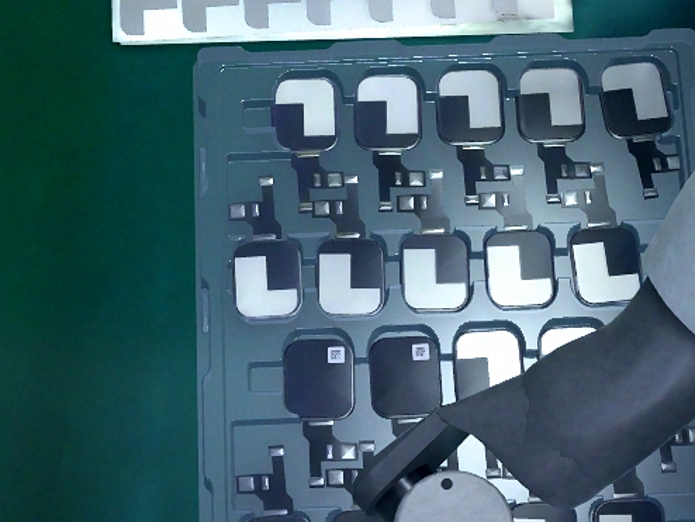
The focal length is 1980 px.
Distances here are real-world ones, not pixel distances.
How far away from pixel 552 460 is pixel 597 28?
328 mm

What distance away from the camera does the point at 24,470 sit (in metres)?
1.069

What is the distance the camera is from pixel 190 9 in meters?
1.154

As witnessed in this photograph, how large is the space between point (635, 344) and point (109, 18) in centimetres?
41.3

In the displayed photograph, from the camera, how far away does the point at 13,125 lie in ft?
3.726

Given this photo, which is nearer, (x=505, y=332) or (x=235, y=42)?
(x=505, y=332)

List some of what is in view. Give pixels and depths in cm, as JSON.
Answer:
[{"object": "display module", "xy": [434, 279], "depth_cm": 108.7}, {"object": "rounded square module", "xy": [612, 251], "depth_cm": 109.2}, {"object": "watch display", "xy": [331, 374], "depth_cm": 107.0}]

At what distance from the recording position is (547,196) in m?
1.102

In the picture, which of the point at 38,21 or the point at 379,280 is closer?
the point at 379,280

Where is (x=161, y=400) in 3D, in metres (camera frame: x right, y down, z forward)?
(-0.102, 0.076, 1.081)

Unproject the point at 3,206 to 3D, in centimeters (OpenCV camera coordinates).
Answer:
(-19.4, -3.1, 112.0)

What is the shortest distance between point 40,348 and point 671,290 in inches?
14.92

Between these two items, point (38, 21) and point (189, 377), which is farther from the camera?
point (38, 21)

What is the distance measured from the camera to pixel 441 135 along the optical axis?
1116mm

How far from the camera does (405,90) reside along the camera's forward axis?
3.687 ft

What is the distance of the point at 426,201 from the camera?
43.37 inches

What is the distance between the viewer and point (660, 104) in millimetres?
1119

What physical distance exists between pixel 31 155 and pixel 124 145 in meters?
0.053
